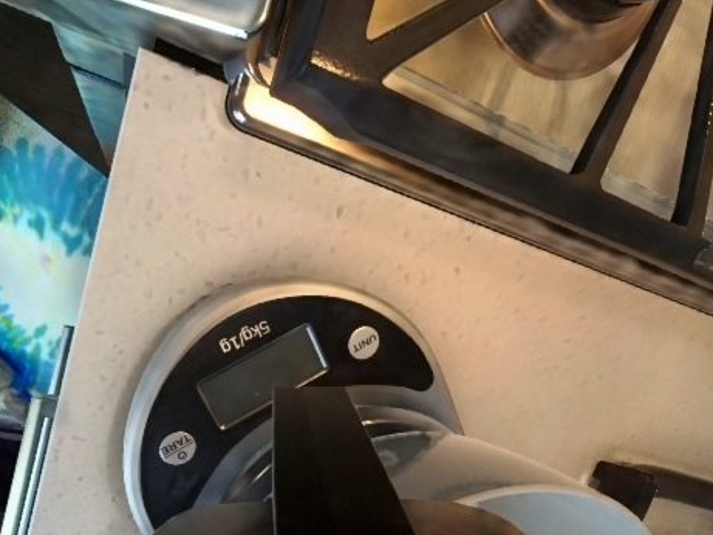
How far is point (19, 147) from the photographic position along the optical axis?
1.948 feet

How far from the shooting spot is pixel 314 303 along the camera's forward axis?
197 millimetres

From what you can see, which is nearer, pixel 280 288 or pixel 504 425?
pixel 280 288

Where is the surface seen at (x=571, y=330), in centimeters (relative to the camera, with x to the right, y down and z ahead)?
(11.9, 3.9, 29.8)

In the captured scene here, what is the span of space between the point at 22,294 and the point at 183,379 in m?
0.63

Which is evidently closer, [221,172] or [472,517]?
[472,517]

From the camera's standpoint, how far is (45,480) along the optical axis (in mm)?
173

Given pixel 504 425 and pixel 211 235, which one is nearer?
pixel 211 235

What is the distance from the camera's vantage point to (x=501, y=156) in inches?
7.92

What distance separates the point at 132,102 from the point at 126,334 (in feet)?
0.30

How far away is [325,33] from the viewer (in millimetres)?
160

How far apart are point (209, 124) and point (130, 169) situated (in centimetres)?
3.6

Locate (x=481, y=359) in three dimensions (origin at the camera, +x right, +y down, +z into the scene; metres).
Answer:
(0.065, 0.052, 0.271)

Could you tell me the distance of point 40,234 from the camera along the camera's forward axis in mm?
626

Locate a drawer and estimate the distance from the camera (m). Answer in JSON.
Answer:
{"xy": [27, 458], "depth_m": 0.228}

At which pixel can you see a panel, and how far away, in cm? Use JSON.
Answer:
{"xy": [107, 112], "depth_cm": 33.7}

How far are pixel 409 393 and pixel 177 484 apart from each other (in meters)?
0.11

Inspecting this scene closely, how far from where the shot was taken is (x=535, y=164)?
0.21 meters

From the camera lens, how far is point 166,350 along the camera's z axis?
0.565 ft
